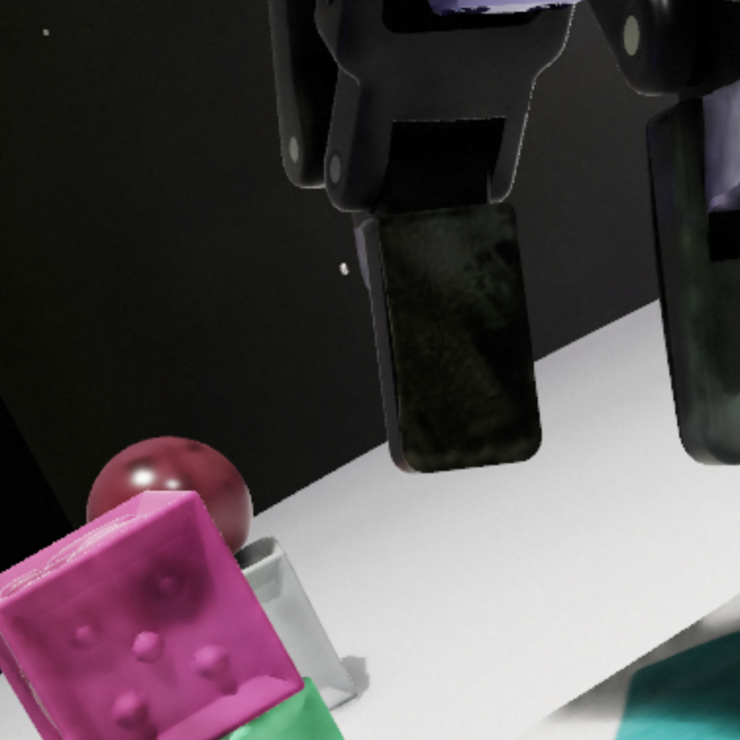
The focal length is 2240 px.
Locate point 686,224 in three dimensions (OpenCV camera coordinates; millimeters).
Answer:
(32, -15, 230)

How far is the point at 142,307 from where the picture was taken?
5.817ft

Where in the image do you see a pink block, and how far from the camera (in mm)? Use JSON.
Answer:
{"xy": [112, 686], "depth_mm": 510}

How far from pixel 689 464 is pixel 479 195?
50.3cm

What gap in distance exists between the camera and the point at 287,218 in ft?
5.429

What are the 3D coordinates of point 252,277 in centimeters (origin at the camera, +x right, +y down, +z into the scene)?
(-8.9, -7.0, 169.6)

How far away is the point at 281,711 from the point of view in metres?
0.524

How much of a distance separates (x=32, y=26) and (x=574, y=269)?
1.585ft

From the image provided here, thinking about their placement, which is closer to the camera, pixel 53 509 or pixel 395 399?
pixel 395 399

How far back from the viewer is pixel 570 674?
2.070 feet

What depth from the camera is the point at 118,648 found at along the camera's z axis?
511 millimetres

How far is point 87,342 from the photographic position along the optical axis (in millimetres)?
1823

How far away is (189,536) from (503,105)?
220 mm

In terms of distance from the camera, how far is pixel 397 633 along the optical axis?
79.0 cm

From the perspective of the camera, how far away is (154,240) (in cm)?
173.9

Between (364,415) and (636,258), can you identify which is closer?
(636,258)

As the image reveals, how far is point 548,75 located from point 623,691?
120.6 cm

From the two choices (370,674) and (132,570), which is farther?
(370,674)
